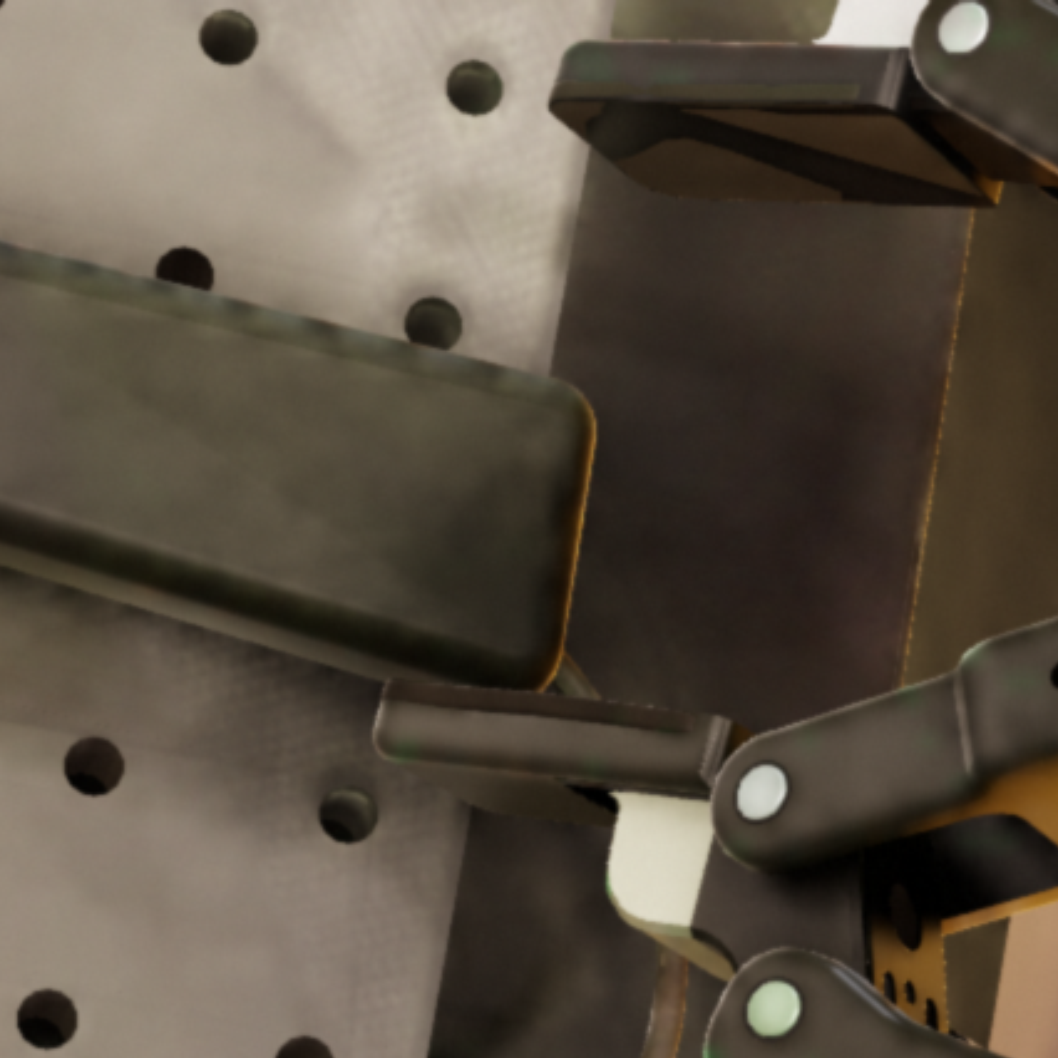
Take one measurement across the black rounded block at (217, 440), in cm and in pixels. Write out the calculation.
Physical span ≈ 3.1 cm
Edge pixels: (174, 617), (252, 303)
Apparent span = √((252 - 174)² + (617 - 303)²) = 324 px
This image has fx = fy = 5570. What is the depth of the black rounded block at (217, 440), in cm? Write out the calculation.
Distance = focal length × physical span / apparent span = 5570 × 3.1 / 324 = 53.3 cm
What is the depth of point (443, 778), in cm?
49.7
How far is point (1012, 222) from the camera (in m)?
1.373
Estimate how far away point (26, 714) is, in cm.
53.6
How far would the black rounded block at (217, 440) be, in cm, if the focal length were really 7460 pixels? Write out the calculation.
Distance = focal length × physical span / apparent span = 7460 × 3.1 / 324 = 71.4 cm
